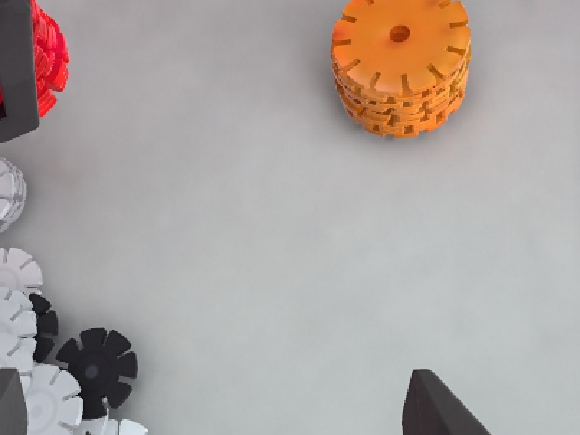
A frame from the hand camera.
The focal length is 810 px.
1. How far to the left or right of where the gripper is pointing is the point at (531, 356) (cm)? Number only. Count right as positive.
9.7
